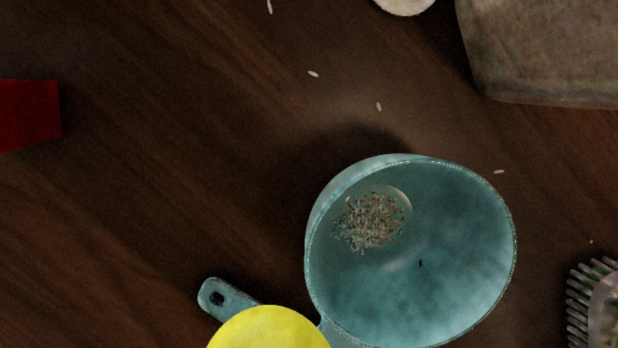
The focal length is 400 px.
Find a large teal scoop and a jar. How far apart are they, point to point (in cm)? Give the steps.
Large teal scoop: pixel (417, 282), depth ~ 21.7 cm
Jar: pixel (530, 43), depth ~ 15.4 cm
Gap in the image plane ~ 11.0 cm
Depth gap = 21.7 - 15.4 = 6.3 cm
Straight-line distance = sqrt(gap in the image plane**2 + depth gap**2) = sqrt(11.0**2 + 6.3**2) = 12.7 cm
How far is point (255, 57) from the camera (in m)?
0.207
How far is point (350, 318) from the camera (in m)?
0.197
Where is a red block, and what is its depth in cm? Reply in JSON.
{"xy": [5, 122], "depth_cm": 16.6}
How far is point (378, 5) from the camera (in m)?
0.201
